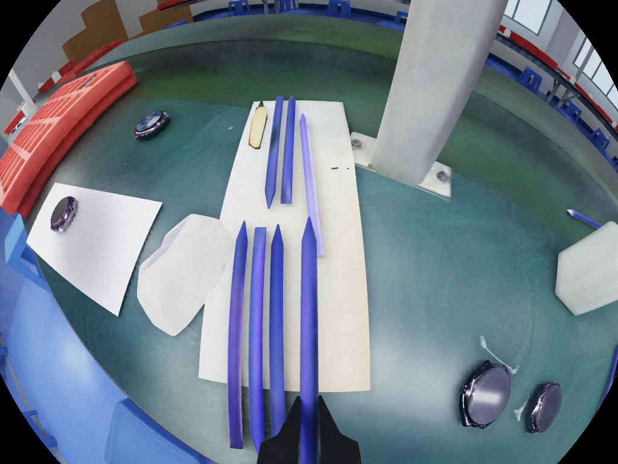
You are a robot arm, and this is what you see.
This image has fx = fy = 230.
the camera and the blue stick at column 236, row 281 less than 170 millimetres apart? Write 1 for yes and 0 for no. Answer: 1
Please identify which of the white metal post at column 441, row 35 and the spot at column 154, row 49 is nearest the camera. Answer: The white metal post at column 441, row 35
Estimate the camera's range to the spot at column 314, row 122. I need it in mm. Answer: Approximately 216 millimetres
Tell me how far it is between the spot at column 154, row 49 and the white paper at column 92, row 259. I need it in mm. Answer: Approximately 696 millimetres
